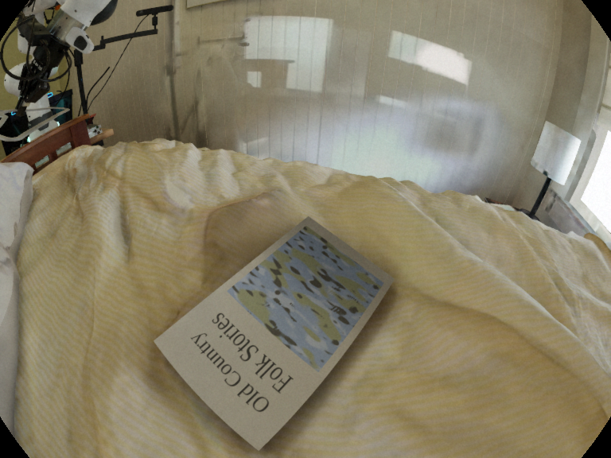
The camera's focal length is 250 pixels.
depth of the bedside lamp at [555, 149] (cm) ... 63.9
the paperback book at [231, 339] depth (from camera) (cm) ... 17.4
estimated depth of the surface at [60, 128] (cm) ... 46.8
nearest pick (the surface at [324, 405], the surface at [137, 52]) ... surface at [324, 405]
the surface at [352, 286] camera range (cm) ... 22.5
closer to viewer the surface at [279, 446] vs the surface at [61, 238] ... surface at [279, 446]
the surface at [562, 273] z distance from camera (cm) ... 23.4
